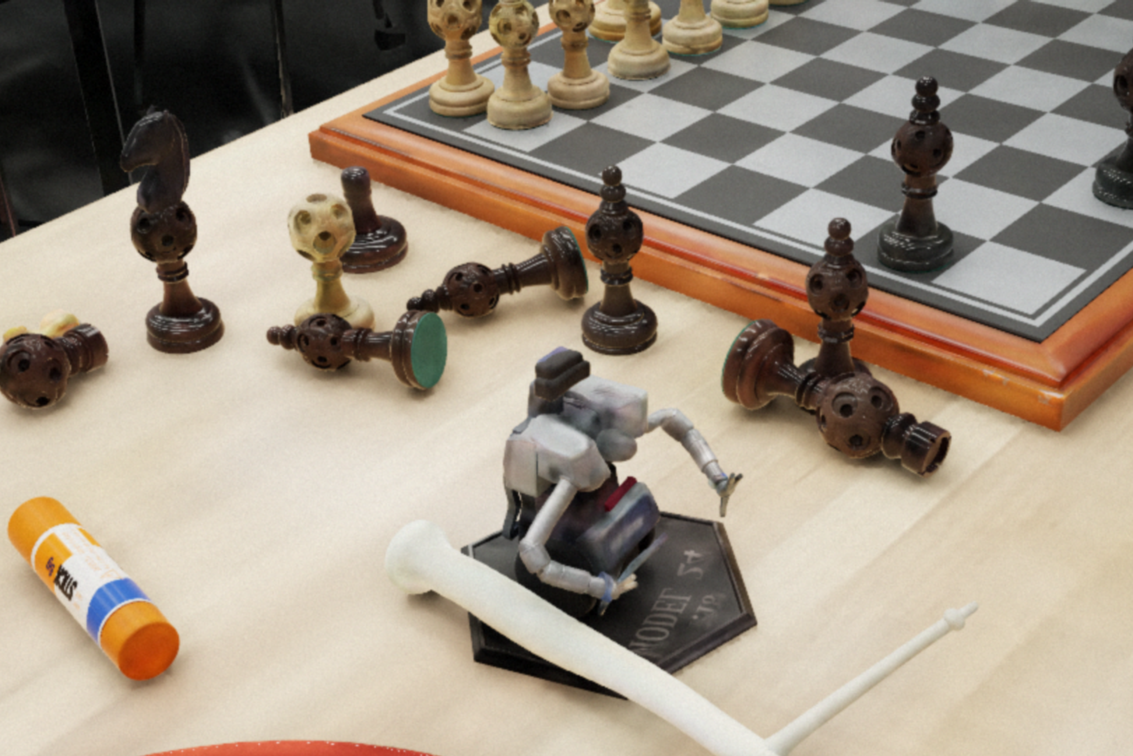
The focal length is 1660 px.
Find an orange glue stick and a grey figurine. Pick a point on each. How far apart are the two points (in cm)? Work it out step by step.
Orange glue stick: at (130, 636), depth ~ 46.5 cm
Grey figurine: at (647, 590), depth ~ 49.1 cm
Offset in the image plane ~ 14.7 cm
Depth offset = 49.1 - 46.5 = 2.6 cm
Total distance = sqrt(offset in the image plane**2 + depth offset**2) = sqrt(14.7**2 + 2.6**2) = 14.9 cm
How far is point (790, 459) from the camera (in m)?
0.548
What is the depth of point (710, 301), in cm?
63.3
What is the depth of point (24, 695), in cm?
47.5
